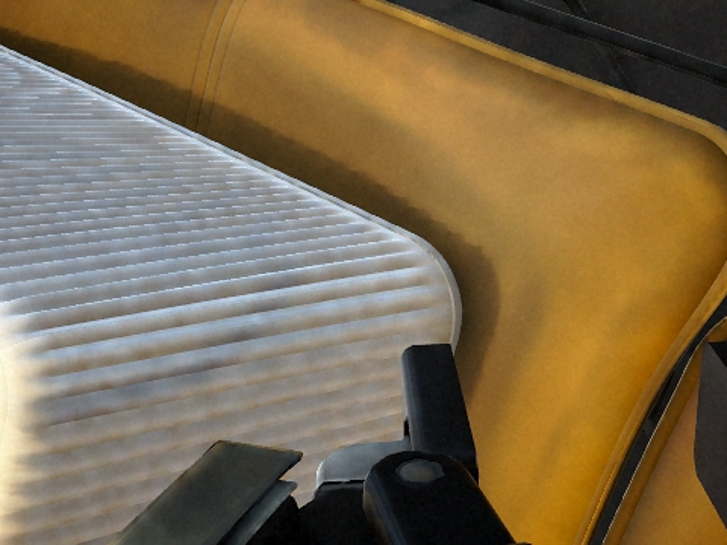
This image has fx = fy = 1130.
(1) Give me the range from the camera to the surface at x=271, y=87. A rough figure will do. Tell me briefly.
Solution: Depth: 42 cm.
(2) Give me the range from the camera to the surface at x=682, y=209. A rough figure will do. Tell me briefly.
Solution: Depth: 30 cm.
(3) Give me the range from the camera to the surface at x=294, y=510. A rough figure will do. Tell me briefly.
Solution: Depth: 12 cm.
(4) Give me the range from the camera to the surface at x=259, y=424. A rough figure will do. Tell me briefly.
Solution: Depth: 29 cm.
(5) Give me the range from the camera to the surface at x=226, y=367. A rough figure will do. Tell me briefly.
Solution: Depth: 27 cm.
